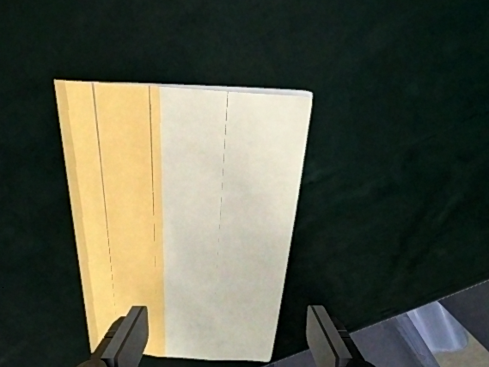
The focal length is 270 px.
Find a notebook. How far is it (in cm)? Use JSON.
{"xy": [196, 157], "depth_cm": 16.8}
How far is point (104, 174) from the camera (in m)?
0.173
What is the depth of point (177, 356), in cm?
22.5
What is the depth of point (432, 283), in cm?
20.1
